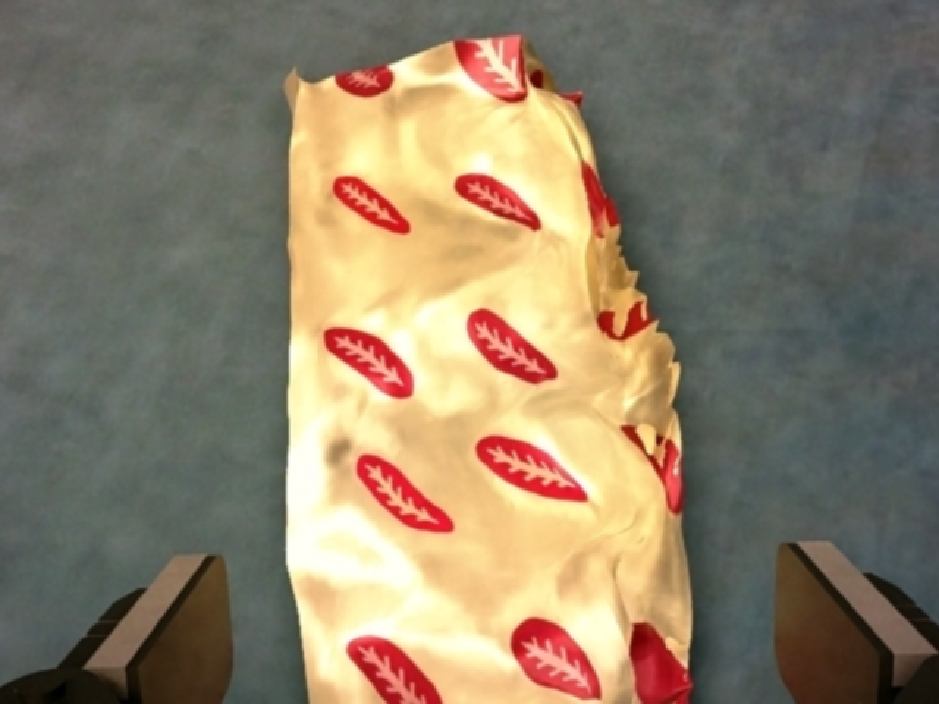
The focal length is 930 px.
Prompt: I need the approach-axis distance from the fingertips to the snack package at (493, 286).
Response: 2.4 inches

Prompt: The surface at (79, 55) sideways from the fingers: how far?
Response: left 4.7 inches

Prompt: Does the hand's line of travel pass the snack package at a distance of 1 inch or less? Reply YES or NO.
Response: NO

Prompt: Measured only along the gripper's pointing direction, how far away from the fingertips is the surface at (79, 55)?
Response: 5.2 inches

